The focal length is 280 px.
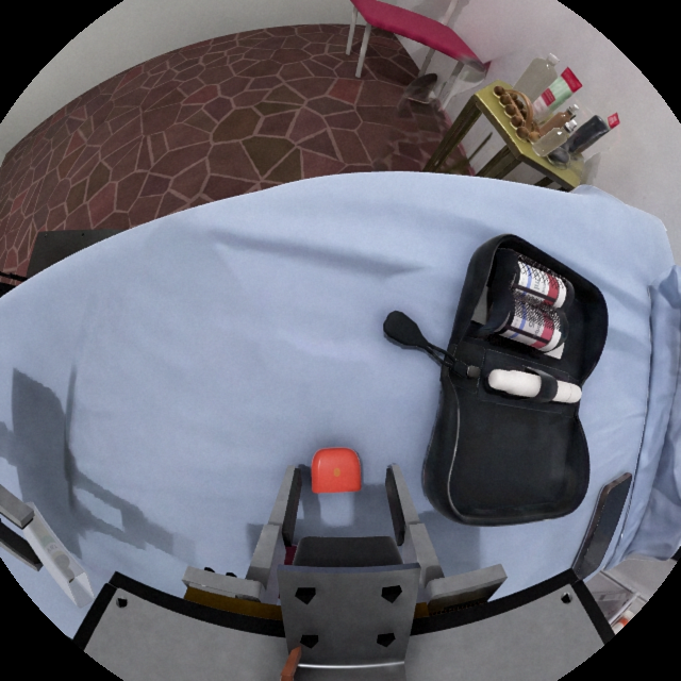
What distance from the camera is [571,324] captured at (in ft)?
0.59

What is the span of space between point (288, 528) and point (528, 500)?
18.3cm

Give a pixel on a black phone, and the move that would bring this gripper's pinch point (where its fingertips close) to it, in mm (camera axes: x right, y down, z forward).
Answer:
(614, 492), offset (328, 108, 40)

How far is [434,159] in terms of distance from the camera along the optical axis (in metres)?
0.66

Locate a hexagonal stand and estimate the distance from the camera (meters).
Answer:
[560,171], 0.417 meters

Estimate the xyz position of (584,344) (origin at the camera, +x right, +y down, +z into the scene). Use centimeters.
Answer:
(21.6, 0.3, 17.9)

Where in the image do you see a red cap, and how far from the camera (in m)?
[342,464], 0.143 m

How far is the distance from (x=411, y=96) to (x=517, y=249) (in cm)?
141.8

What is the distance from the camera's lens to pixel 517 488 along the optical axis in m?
0.16

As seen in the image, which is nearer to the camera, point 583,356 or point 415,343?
point 415,343

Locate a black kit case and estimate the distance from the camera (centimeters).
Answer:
(477, 451), 15.7 centimeters

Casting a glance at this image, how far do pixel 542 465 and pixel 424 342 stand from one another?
0.476 feet

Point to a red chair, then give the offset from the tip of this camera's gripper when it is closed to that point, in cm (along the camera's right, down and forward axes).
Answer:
(433, 42), offset (35.8, -122.8, 43.9)

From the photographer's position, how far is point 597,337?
0.544ft

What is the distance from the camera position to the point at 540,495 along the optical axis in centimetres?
15.7

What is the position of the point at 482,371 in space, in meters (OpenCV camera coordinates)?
(0.094, 0.021, 0.167)

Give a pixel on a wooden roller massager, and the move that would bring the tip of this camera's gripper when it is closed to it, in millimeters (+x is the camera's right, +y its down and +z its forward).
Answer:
(511, 97), offset (415, -668, 259)

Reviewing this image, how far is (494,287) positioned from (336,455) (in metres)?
0.14

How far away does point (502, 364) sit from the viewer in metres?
0.17

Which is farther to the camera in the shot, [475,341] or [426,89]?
[426,89]

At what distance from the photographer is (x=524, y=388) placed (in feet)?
0.48

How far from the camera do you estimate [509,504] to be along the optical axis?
15.4 cm

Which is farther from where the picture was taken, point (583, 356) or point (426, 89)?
point (426, 89)
